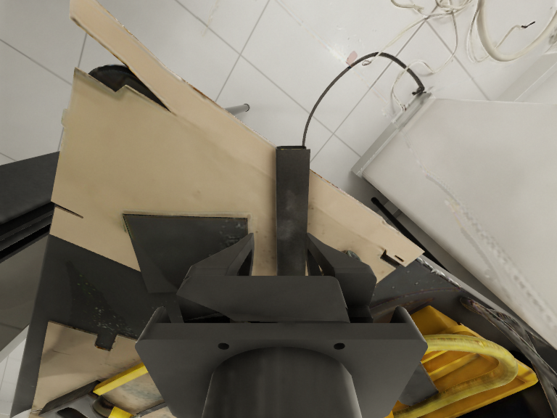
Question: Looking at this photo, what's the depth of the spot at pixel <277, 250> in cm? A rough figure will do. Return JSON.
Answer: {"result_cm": 20}

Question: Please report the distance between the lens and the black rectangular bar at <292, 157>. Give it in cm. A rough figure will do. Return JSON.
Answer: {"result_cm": 15}

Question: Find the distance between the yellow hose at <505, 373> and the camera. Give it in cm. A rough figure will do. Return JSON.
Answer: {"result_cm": 23}

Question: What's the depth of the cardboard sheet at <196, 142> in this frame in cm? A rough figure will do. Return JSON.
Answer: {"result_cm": 16}

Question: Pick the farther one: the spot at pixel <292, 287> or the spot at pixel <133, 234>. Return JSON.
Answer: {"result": "spot at pixel <133, 234>"}

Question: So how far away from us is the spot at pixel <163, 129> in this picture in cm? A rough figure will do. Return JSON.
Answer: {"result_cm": 16}

